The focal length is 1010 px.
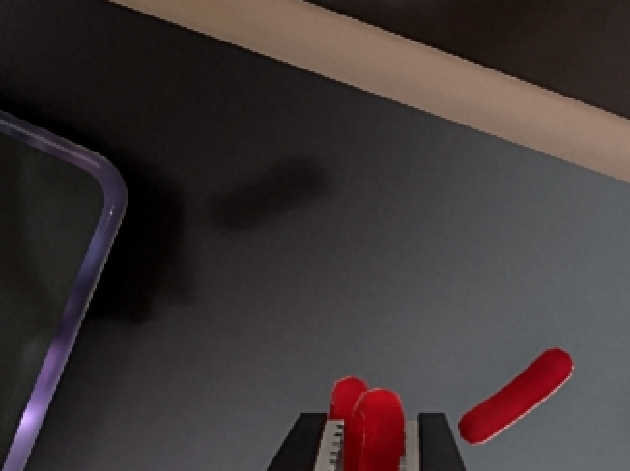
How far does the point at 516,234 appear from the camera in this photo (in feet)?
0.711

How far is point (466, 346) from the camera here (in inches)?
8.71

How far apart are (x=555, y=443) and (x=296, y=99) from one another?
95 mm

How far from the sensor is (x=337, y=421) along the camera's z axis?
173 millimetres

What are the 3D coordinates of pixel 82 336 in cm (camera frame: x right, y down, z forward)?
(-5.1, 2.3, 22.9)

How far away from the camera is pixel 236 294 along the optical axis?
224mm

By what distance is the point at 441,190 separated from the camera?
217 mm

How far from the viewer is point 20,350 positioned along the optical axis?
0.722 ft

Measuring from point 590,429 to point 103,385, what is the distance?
4.34 inches

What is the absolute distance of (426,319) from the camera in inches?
8.71

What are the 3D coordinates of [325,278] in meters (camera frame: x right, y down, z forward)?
(0.002, 0.010, 0.222)

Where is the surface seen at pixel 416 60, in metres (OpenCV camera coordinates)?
(0.021, -0.036, 0.213)

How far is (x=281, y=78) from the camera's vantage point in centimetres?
21.7

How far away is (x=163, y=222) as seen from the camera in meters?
0.223
